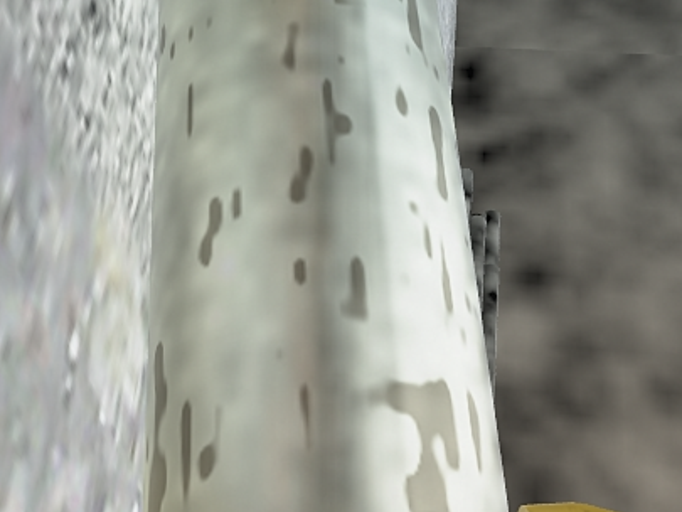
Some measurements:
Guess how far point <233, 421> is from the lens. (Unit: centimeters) 9.2 cm
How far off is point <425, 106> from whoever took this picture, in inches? 4.4 in
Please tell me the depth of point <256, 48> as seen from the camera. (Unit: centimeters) 11.0 cm
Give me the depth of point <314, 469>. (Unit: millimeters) 88 mm
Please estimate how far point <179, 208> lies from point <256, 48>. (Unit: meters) 0.018 m
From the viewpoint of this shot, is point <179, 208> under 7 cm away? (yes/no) no
